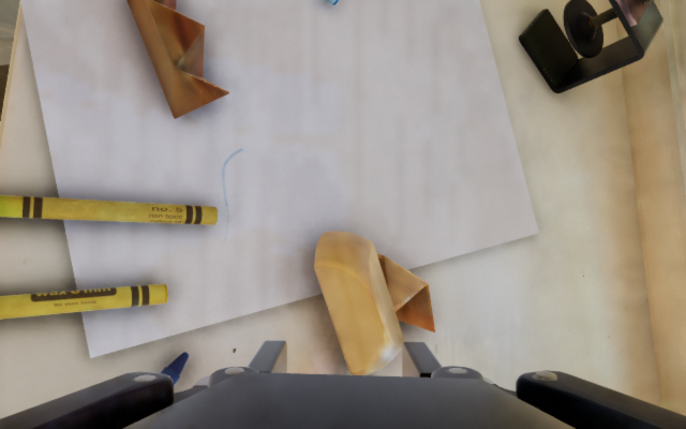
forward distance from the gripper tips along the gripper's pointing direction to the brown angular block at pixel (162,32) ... 2.0 inches
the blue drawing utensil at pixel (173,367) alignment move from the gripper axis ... Left: 2.7 inches, down: 0.4 inches
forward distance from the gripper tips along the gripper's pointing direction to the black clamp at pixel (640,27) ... 6.8 inches
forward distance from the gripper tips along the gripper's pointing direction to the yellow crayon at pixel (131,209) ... 1.8 inches
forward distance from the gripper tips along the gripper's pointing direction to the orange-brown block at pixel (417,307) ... 4.2 inches
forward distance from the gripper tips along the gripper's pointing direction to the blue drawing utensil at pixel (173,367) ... 1.9 inches
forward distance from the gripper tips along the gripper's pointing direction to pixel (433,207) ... 5.6 inches
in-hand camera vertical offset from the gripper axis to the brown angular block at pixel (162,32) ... Up: 5.0 inches
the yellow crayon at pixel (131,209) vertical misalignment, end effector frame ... Up: 2.1 inches
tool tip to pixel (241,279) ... 3.5 inches
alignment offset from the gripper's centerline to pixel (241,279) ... Left: 1.8 inches, up: 0.9 inches
